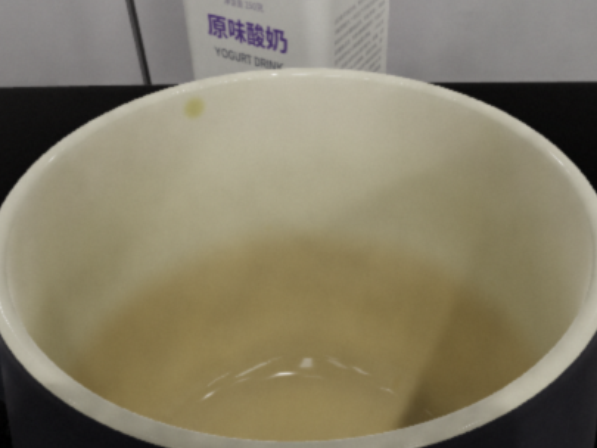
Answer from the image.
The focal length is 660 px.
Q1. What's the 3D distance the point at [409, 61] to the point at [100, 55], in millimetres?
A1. 154mm.

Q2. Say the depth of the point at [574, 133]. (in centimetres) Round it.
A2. 29cm.

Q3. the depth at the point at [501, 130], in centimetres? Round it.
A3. 10cm.

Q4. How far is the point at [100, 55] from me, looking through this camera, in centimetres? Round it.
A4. 33cm.

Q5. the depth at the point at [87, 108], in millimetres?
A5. 323mm.

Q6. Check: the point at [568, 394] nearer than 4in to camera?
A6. Yes.

